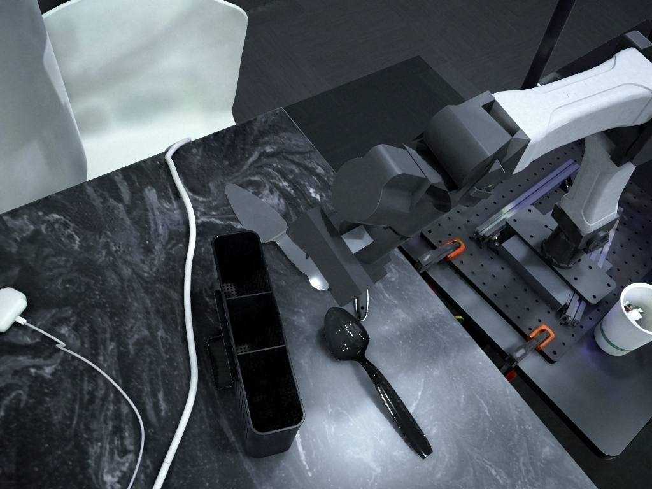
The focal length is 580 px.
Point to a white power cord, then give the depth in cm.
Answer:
(192, 225), 84.4 cm

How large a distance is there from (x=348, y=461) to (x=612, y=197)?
0.498 meters

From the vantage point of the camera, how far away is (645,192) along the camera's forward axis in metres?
1.162

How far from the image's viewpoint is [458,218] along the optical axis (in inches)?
41.06

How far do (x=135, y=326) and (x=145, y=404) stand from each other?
10.9 centimetres

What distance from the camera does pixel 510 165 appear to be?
53.2cm

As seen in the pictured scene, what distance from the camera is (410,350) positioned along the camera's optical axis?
806 millimetres

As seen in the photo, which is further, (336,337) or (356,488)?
(336,337)

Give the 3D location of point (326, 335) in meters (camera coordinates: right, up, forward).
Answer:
(0.000, -0.122, 0.779)

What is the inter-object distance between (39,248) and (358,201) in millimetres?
538

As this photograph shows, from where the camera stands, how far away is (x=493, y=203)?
1.074 metres

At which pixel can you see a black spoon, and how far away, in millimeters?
(337,322), 793 millimeters

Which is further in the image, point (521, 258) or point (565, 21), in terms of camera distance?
point (565, 21)

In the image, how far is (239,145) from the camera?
3.187ft

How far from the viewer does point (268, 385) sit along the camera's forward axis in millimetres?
748

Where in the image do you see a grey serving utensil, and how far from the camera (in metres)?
[255,221], 0.889 metres

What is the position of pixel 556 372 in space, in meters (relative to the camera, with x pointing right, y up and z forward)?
(0.364, -0.202, 0.914)

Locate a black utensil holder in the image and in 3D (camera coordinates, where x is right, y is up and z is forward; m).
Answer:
(254, 379), at (-0.091, -0.172, 0.734)

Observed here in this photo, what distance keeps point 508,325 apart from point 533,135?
506mm

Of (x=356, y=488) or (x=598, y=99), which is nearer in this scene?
(x=598, y=99)

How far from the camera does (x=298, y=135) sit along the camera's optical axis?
1002 millimetres
